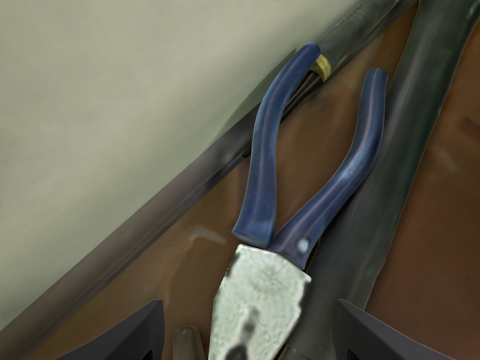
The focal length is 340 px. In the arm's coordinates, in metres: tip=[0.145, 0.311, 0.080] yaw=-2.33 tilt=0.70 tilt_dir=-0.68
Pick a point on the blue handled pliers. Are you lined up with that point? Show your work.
Blue handled pliers: pixel (268, 297)
Going straight down, the gripper lands at: (252, 318)
Offset right in the picture ≈ 0.007 m
Offset up in the picture ≈ 0.008 m
Picture right, in the arm's axes = (cos(yaw), sin(yaw)) = (cos(-2.33), sin(-2.33)) = (-0.688, -0.725)
Picture up, in the arm's axes = (-sin(yaw), cos(yaw)) = (0.725, -0.688)
Move = offset right · picture right + offset up · picture up = 0.007 · (-0.688, -0.725) + 0.008 · (0.725, -0.688) = (0.001, -0.011) m
New position = tip + move = (0.145, 0.311) + (0.001, -0.011) = (0.146, 0.300) m
Length of the move = √(0.001² + (-0.011)²) = 0.011 m
Lined up (within 0.02 m)? 0.011 < 0.02, so yes
